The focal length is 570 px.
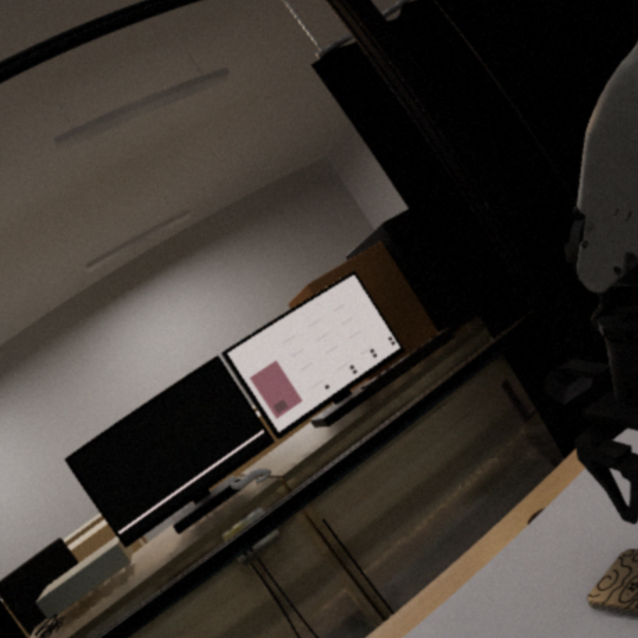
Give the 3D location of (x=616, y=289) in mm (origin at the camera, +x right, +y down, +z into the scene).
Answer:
(226, -28, 399)

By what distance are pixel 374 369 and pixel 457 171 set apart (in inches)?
31.57

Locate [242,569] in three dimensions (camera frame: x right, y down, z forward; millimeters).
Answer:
(-248, 766, 1647)

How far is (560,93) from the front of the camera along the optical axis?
4.677 ft

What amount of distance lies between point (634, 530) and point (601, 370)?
0.230m

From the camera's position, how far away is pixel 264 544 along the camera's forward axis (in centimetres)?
164.0

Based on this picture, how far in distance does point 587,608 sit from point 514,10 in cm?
150.9

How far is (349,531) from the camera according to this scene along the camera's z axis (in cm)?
179.5

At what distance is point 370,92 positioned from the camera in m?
1.732

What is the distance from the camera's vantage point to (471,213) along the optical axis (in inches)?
67.87

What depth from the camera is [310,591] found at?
1.698m

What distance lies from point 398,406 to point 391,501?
0.331 meters

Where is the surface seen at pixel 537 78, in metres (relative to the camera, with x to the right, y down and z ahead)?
(0.609, -0.715, 1.487)

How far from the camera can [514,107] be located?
1.588 meters

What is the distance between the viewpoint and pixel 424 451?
6.441 feet

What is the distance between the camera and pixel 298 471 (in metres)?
1.775
